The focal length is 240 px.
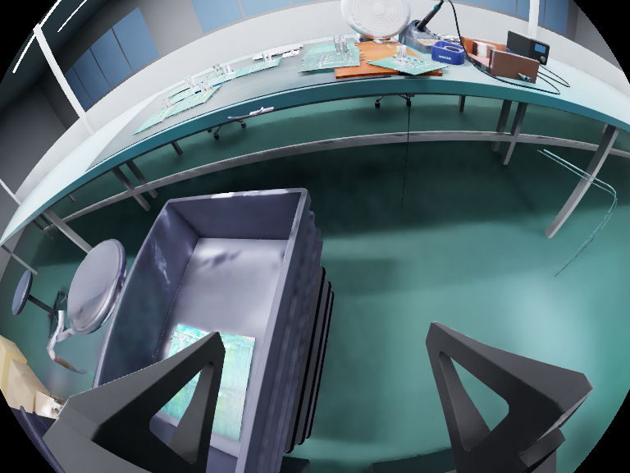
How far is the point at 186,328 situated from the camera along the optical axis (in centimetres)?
54.0

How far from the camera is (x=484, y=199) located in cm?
104.1

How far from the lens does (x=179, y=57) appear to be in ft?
2.57

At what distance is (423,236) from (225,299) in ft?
2.76

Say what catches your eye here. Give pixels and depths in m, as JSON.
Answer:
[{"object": "crate", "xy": [201, 244], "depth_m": 0.703}, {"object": "blue container", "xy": [444, 50], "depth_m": 0.372}, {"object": "green circuit board", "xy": [417, 66], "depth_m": 0.350}]

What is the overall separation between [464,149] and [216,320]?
5.335 feet

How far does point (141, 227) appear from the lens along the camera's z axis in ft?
4.76

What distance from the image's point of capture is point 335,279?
0.96 meters

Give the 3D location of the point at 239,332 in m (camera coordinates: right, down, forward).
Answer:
(-0.177, 0.224, 0.512)

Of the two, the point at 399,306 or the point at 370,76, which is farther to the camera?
the point at 399,306

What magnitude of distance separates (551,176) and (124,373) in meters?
2.29

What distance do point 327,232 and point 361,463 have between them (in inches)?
37.81

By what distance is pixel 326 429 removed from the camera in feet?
2.07

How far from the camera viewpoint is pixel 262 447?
0.28m

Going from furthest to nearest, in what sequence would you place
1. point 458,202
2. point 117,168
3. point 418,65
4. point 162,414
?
point 117,168 → point 458,202 → point 162,414 → point 418,65

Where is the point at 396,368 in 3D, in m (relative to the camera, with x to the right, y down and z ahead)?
(0.282, 0.455, 0.716)

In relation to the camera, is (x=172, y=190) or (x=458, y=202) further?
(x=172, y=190)

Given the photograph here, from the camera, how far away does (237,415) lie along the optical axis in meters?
0.40
